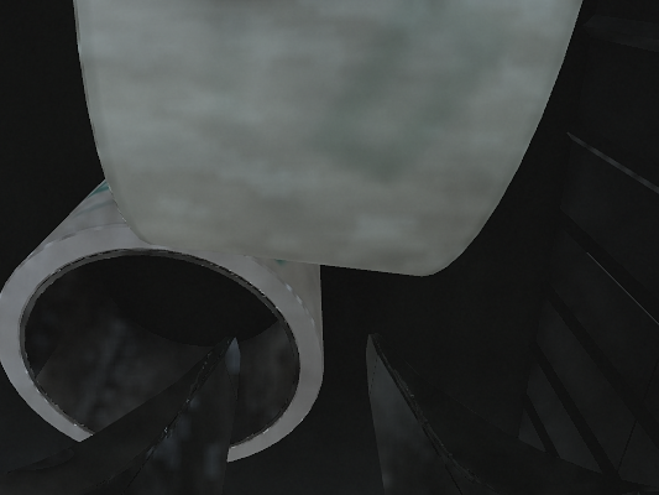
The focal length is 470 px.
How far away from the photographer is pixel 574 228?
0.159 meters

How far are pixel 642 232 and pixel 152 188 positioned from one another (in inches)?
4.90

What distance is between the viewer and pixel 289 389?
0.143 metres

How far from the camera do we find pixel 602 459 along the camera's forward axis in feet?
0.507

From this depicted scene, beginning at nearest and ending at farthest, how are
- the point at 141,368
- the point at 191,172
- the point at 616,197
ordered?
1. the point at 191,172
2. the point at 616,197
3. the point at 141,368

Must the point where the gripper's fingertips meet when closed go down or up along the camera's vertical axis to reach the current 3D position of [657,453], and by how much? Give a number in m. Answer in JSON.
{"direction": "down", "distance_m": 0.031}

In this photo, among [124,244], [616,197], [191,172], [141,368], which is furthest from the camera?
[141,368]

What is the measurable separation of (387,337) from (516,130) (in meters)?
0.150

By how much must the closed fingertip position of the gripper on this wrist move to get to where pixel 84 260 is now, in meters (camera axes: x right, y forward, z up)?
(-0.052, -0.023, 0.021)

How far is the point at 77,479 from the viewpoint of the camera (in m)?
0.059

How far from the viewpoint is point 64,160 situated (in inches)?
6.04

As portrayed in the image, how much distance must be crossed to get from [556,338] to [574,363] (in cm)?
1.3

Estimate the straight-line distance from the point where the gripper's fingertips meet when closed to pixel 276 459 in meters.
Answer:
0.130

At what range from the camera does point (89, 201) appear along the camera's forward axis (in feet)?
0.439

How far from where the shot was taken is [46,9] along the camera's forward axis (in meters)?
0.131

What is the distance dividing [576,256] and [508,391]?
8.4 cm

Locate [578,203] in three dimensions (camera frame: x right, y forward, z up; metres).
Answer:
(0.082, 0.158, 0.015)

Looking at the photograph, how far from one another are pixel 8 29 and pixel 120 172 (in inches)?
4.39

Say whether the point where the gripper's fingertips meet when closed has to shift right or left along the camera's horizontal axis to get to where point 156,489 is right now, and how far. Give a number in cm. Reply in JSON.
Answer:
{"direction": "left", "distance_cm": 2.0}

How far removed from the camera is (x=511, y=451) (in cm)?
7.0

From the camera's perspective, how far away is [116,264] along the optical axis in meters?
0.175

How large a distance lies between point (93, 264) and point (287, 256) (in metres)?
0.119

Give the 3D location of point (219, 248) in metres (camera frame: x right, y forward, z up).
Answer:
(-0.019, 0.081, 0.000)

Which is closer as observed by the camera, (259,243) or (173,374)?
(259,243)

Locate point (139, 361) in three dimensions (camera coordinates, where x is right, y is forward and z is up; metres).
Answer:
(-0.073, 0.177, -0.044)

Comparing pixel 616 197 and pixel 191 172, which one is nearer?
pixel 191 172

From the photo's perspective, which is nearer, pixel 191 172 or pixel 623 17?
pixel 191 172
